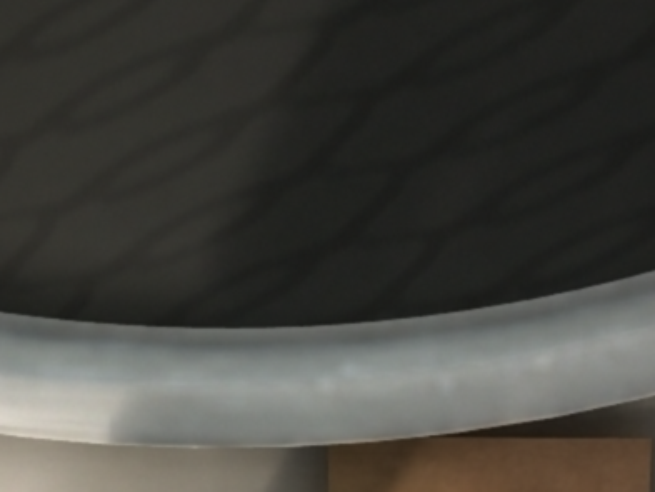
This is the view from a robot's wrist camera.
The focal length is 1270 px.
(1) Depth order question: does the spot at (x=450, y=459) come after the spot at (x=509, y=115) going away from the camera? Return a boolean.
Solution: True
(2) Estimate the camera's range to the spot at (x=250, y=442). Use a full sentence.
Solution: The z-distance from the camera to the spot at (x=250, y=442) is 168 mm.
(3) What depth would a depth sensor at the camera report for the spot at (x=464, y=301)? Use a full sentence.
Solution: The distance between the camera and the spot at (x=464, y=301) comes out to 171 mm.
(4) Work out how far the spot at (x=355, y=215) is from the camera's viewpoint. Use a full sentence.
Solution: From the lens, the spot at (x=355, y=215) is about 170 mm away.
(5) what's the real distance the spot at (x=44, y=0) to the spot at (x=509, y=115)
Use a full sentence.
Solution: The vector from the spot at (x=44, y=0) to the spot at (x=509, y=115) has a length of 62 mm.
